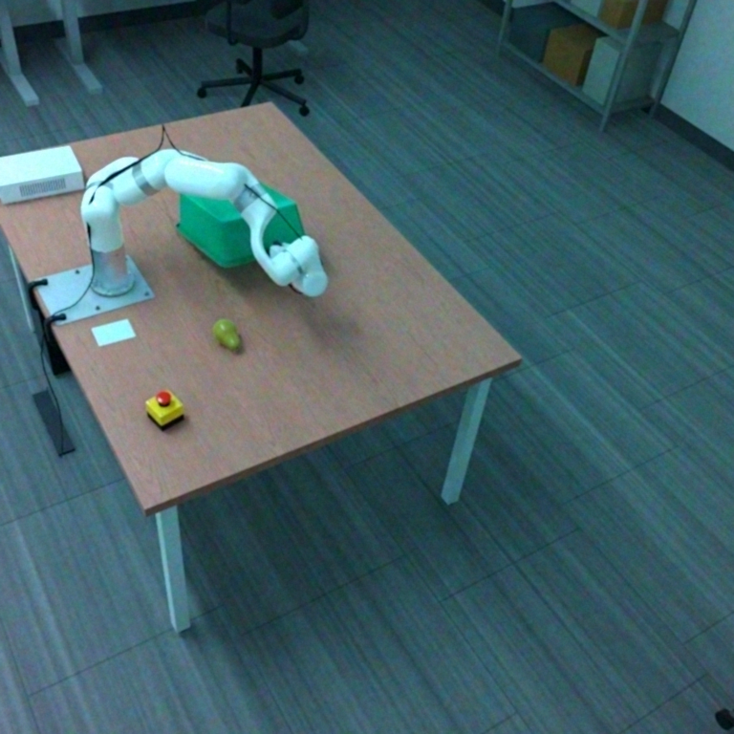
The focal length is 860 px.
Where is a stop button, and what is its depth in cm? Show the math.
Location: (160, 415)
Edge pixels: (153, 397), (176, 423)
Apparent size = √((176 − 153)² + (423 − 397)²) = 35 px
Actual size ≈ 8.8 cm
Depth = focal length × actual size / apparent size = 860 × 8.8 / 35 = 216.2 cm
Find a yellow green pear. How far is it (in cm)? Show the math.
Location: (225, 327)
Edge pixels: (214, 324), (239, 340)
Apparent size = √((239 − 214)² + (340 − 324)²) = 30 px
Actual size ≈ 8.4 cm
Depth = focal length × actual size / apparent size = 860 × 8.4 / 30 = 240.8 cm
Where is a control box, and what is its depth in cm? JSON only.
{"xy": [18, 173], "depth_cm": 276.6}
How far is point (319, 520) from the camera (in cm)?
290.7
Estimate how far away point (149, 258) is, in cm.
264.4
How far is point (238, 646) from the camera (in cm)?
256.5
